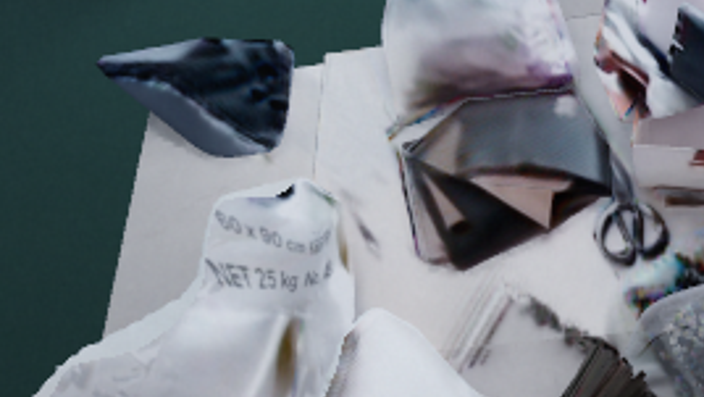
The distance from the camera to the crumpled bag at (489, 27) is 154 cm.
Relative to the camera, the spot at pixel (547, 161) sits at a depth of 143 cm.
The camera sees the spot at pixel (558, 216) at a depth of 139 cm.
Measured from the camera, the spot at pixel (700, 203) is 130 cm away.
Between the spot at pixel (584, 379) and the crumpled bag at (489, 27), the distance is 66 cm.
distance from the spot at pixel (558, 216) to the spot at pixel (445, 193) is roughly 20 cm
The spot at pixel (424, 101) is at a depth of 158 cm.
